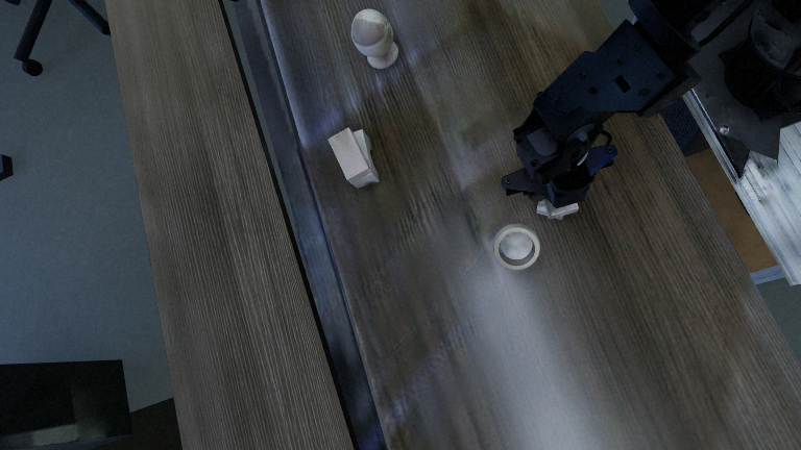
<question>I want to know how far the arch block located at [362, 142] is from the camera.
(1) 89.0 centimetres (2) 39.6 centimetres (3) 59.4 centimetres</question>
<answer>(3)</answer>
<question>Would you mind estimating how wide the ring located at [529, 232] is?
(1) 4.1 centimetres (2) 1.1 centimetres (3) 2.2 centimetres</question>
<answer>(1)</answer>
<question>Grasp planning: width of the egg located at [366, 20]?
(1) 2.3 centimetres (2) 0.7 centimetres (3) 4.1 centimetres (4) 1.3 centimetres</question>
<answer>(3)</answer>
